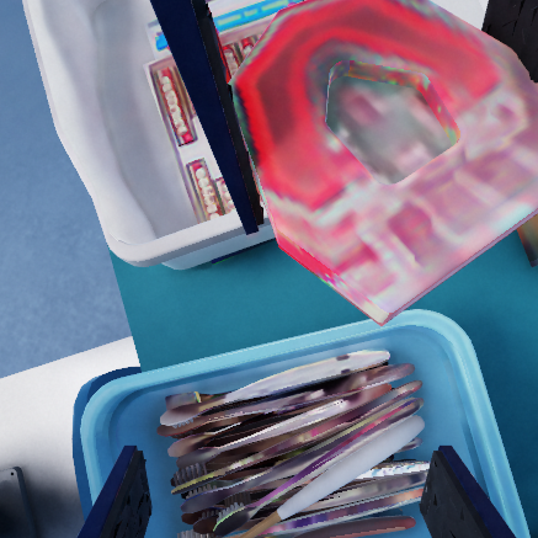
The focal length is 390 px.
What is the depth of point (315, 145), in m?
0.093
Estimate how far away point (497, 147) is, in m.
0.088
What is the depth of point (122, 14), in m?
0.383
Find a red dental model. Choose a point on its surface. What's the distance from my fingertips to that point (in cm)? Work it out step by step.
Where the fingertips would meet: pixel (286, 480), depth ~ 12.1 cm
Red dental model: pixel (357, 174), depth ~ 9.0 cm
Forward = object depth - fingertip depth = 9.0 - 12.1 = -3.1 cm
Right of the fingertips ~ 1.4 cm
Down from the fingertips ~ -8.4 cm
Straight-line distance = sqrt(forward**2 + right**2 + down**2) = sqrt((-3.1)**2 + 1.4**2 + (-8.4)**2) = 9.1 cm
